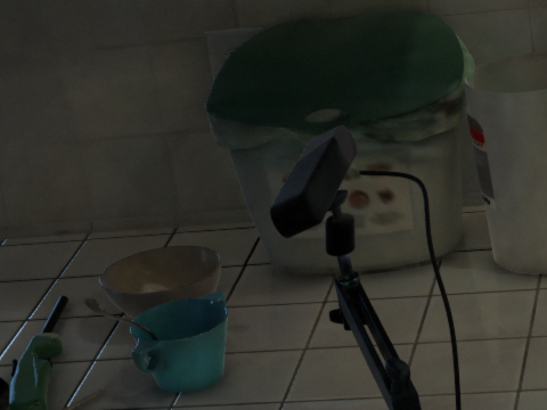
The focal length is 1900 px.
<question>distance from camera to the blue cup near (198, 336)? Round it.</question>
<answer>1.8 m</answer>
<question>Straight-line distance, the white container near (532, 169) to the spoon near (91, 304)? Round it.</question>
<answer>0.5 m</answer>
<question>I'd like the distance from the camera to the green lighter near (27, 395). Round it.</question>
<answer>1.9 m</answer>
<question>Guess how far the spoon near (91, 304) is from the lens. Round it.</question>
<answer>1.7 m</answer>
